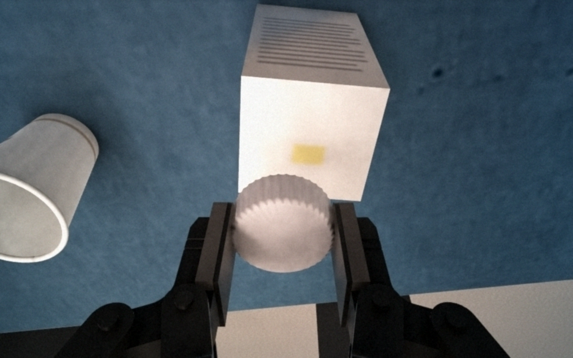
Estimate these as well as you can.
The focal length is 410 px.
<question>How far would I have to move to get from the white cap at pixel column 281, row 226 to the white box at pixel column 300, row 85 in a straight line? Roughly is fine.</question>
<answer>6 cm</answer>
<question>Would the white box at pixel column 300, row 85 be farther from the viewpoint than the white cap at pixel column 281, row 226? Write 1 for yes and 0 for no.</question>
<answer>1</answer>
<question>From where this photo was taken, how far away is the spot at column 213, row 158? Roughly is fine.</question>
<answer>33 cm</answer>
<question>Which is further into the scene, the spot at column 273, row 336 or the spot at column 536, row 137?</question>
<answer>the spot at column 273, row 336</answer>
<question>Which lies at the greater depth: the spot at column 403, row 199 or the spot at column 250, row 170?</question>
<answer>the spot at column 403, row 199</answer>
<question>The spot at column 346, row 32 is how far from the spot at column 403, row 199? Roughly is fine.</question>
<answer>17 cm</answer>
